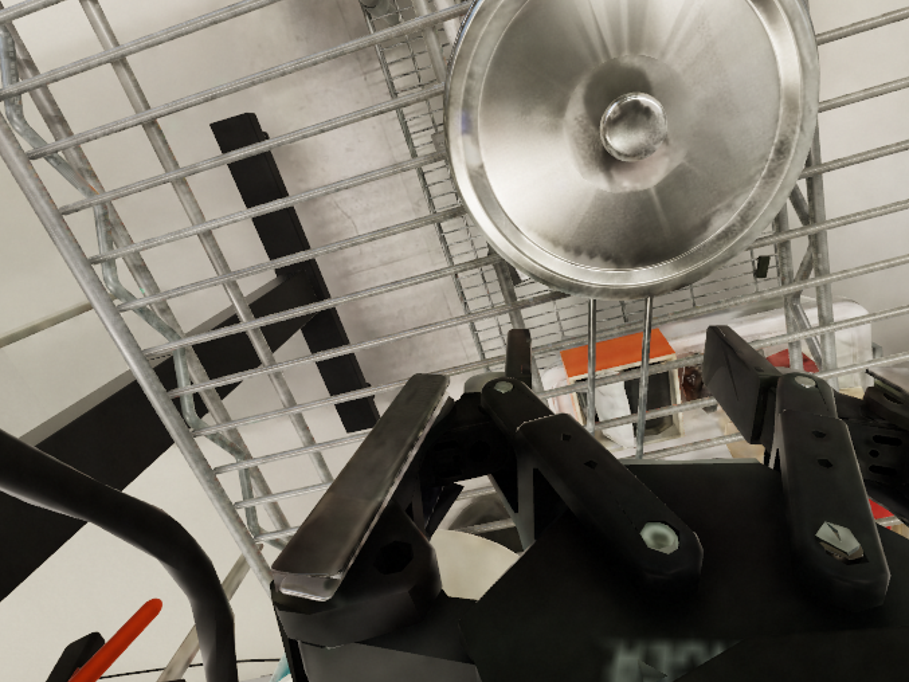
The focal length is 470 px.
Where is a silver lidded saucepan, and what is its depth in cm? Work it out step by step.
Position in the image: (619, 31)
Edge pixels: (467, 19), (795, 183)
Size in pixels = √((795 - 467)² + (183 - 19)²) = 367 px
True size ≈ 9.7 cm
Distance from the camera = focal length · true size / size in pixels = 470 · 9.7 / 367 = 12.4 cm
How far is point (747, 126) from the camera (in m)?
0.126
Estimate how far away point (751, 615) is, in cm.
6.5
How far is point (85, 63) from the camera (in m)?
0.155
